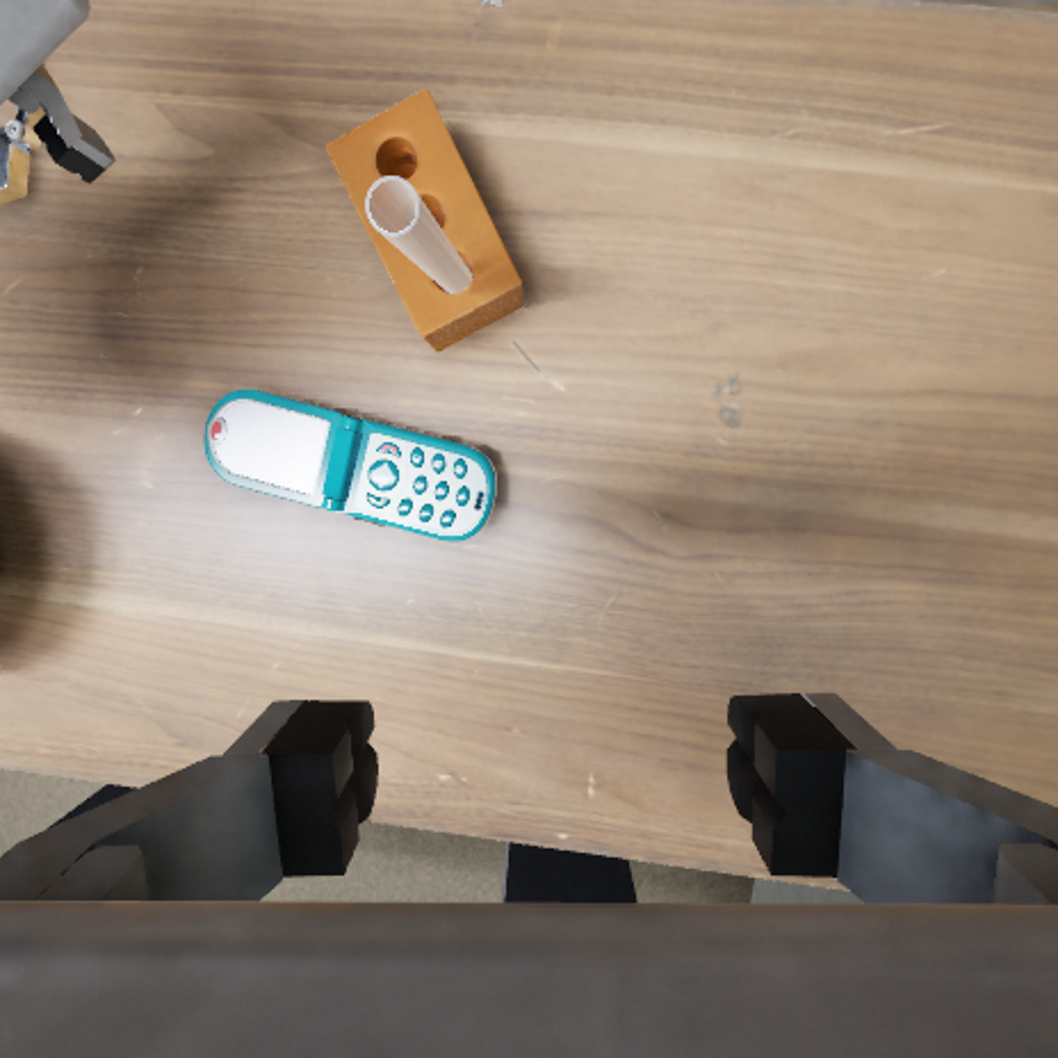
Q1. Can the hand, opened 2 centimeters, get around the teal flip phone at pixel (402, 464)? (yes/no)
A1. no

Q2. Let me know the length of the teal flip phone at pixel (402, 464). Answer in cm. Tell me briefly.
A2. About 15.9 centimeters, I think.

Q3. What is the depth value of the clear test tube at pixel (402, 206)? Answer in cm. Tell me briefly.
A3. Around 17.5 centimeters.

